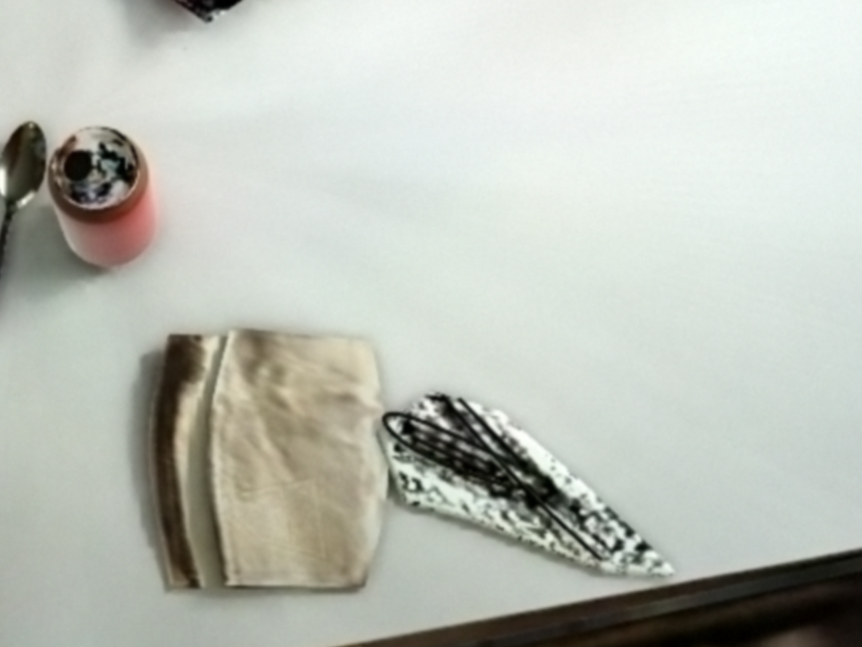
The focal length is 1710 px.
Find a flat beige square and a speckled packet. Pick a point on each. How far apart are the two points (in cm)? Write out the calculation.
Flat beige square: at (289, 464), depth ~ 112.3 cm
Speckled packet: at (496, 464), depth ~ 112.6 cm
Gap in the image plane ~ 13.7 cm
Depth gap = 112.6 - 112.3 = 0.3 cm
Total distance = sqrt(gap in the image plane**2 + depth gap**2) = sqrt(13.7**2 + 0.3**2) = 13.7 cm
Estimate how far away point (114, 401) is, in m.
1.150
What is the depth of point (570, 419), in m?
1.141
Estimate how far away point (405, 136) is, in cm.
121.2
